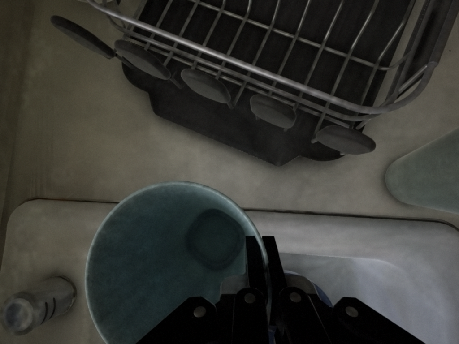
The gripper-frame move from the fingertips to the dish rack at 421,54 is 15.7 centimeters right, 11.0 centimeters up and 13.3 centimeters forward.
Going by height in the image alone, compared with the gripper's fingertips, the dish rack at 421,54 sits higher.
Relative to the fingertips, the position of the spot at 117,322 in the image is lower.
